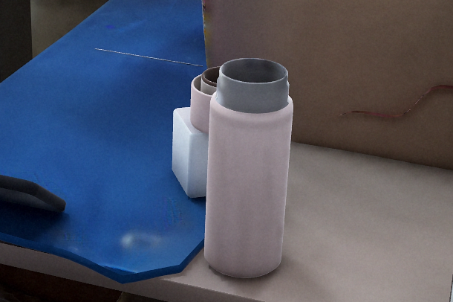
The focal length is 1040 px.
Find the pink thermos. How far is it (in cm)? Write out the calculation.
Location: (248, 104)
Edge pixels: (240, 277), (254, 58)
Span in pixels = sqrt((254 - 240)**2 + (277 - 58)**2) = 219 px
Actual span ~ 16.9 cm
Depth = focal length * actual span / span in pixels = 1040 * 16.9 / 219 = 80.3 cm
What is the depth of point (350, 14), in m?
0.963
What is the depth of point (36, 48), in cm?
215.4
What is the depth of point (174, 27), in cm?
130.1
